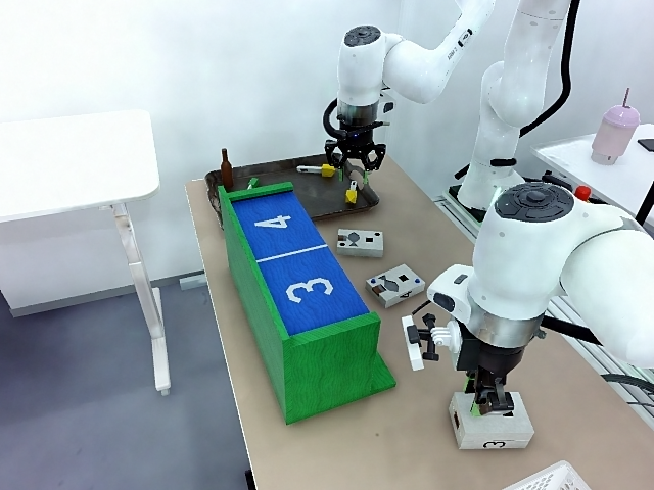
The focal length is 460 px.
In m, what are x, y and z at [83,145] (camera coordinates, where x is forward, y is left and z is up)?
(1.378, 0.728, 0.298)

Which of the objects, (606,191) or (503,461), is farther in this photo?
(606,191)

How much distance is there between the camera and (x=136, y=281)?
5.410 feet

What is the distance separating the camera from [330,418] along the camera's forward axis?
0.71 m

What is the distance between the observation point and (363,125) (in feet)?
3.16

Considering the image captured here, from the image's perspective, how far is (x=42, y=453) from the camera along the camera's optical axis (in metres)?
1.56

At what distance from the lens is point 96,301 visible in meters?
2.11

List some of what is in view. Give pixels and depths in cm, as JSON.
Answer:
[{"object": "off-white rectangular block", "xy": [515, 444], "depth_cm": 67.7}, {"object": "rack", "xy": [334, 365], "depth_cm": 65.4}, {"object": "white rectangular block", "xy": [370, 247], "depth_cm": 100.6}, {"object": "brown bottle", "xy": [226, 168], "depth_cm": 117.2}]

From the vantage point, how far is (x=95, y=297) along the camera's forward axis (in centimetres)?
209.8

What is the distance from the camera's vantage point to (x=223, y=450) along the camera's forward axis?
1.58m

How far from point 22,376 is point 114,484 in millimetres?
638

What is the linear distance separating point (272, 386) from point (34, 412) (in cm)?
139.0

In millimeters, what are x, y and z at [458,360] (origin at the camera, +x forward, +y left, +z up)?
(572, -163, -144)

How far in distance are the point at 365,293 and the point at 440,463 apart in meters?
0.35

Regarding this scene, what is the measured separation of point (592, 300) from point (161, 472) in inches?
59.82

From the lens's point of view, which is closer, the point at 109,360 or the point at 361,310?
the point at 361,310

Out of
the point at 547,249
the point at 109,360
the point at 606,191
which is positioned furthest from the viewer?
the point at 109,360

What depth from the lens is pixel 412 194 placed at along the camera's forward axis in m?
1.22
